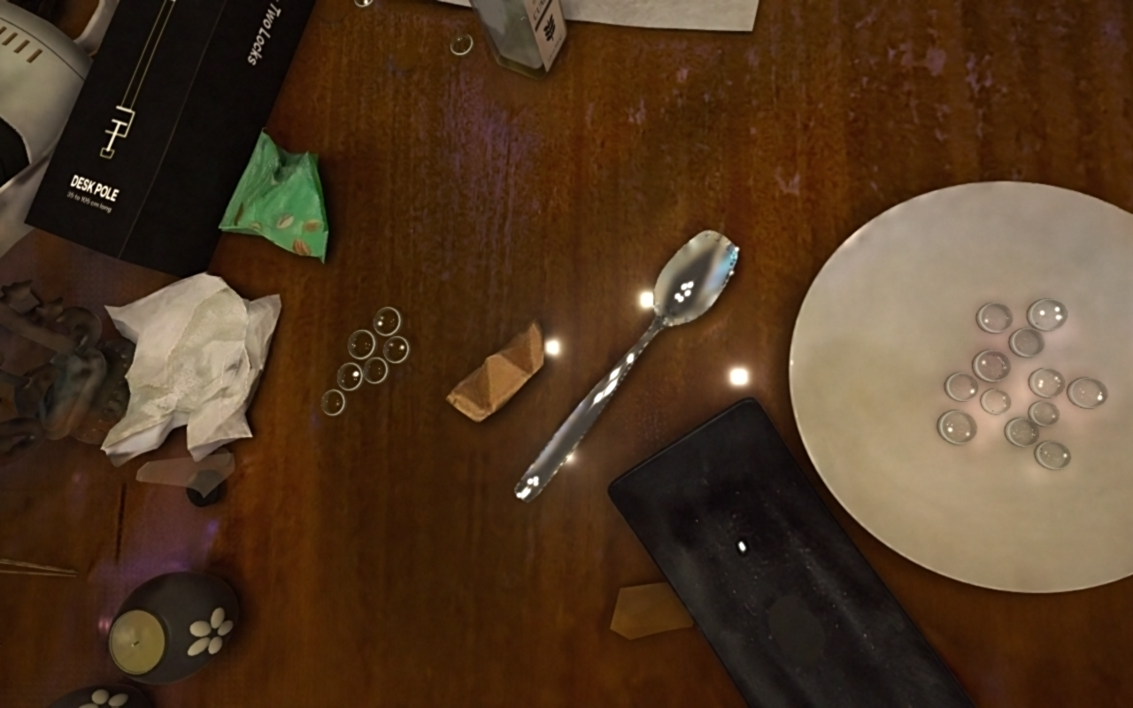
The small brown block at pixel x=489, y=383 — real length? 7.2 cm.
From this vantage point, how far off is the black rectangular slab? Around 31.0 cm.
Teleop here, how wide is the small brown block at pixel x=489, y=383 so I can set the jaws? Somewhere near 2.9 cm.
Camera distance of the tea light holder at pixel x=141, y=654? Somewhere near 32.7 cm.
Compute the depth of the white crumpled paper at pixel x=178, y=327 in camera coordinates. Somewhere near 37.5 cm.
